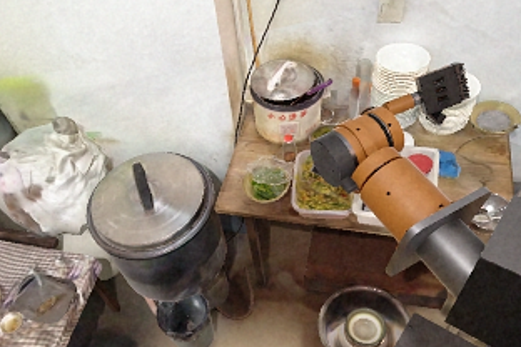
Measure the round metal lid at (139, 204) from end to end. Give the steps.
Physical size ~ 44.2 cm
Edges: (96, 226), (200, 175)
Apparent size = sqrt((200 - 96)**2 + (226 - 175)**2) = 116 px
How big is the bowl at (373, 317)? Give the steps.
Physical size ~ 16.6 cm
Edges: (345, 326), (385, 326)
Apparent size = 385 - 345 = 40 px
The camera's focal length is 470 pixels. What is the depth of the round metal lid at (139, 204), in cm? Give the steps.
Depth = focal length * physical size / apparent size = 470 * 44.2 / 116 = 179.1 cm
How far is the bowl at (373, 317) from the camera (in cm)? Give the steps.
Depth = focal length * physical size / apparent size = 470 * 16.6 / 40 = 195.1 cm
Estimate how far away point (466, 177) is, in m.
1.65
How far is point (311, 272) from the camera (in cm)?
221.0
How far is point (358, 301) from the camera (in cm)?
217.7
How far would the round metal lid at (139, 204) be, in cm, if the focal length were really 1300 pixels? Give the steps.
Depth = focal length * physical size / apparent size = 1300 * 44.2 / 116 = 495.3 cm
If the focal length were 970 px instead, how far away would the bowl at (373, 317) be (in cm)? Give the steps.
Depth = focal length * physical size / apparent size = 970 * 16.6 / 40 = 402.6 cm
